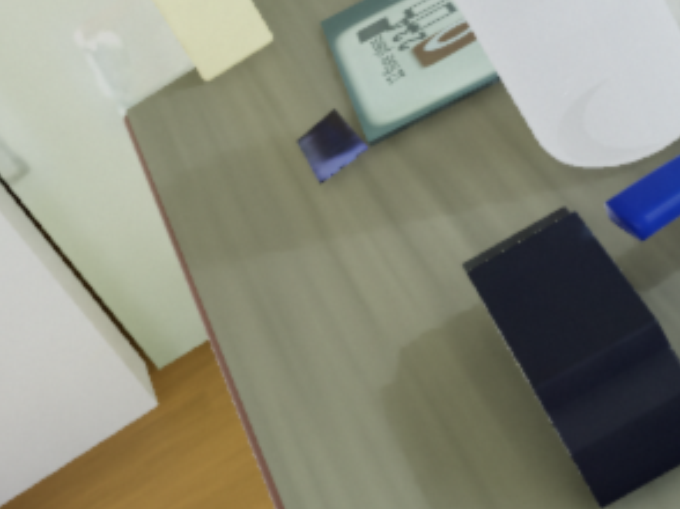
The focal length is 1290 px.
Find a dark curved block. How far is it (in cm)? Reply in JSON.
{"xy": [590, 343], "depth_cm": 41.1}
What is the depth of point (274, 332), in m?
0.561
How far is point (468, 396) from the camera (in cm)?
48.4
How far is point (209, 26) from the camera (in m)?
0.738
